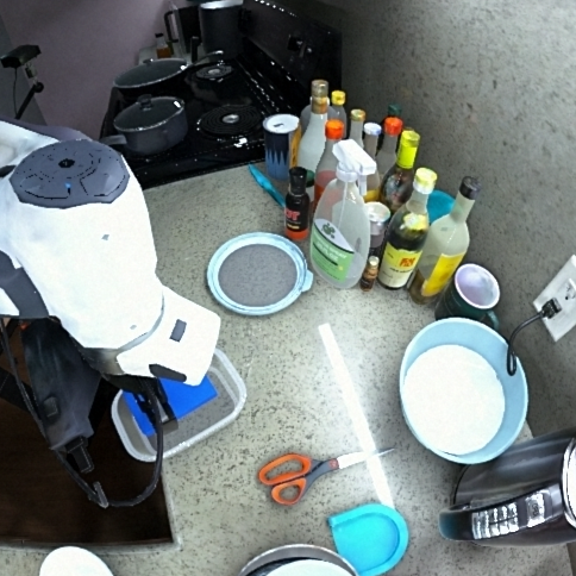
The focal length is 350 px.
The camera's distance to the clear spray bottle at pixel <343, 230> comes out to 53.8 cm.
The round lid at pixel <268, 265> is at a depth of 67.2 cm.
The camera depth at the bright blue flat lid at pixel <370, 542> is 40.0 cm.
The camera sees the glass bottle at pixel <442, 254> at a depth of 50.6 cm.
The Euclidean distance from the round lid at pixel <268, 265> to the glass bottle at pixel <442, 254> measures 32.3 cm.
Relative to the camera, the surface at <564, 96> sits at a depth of 29.8 cm.
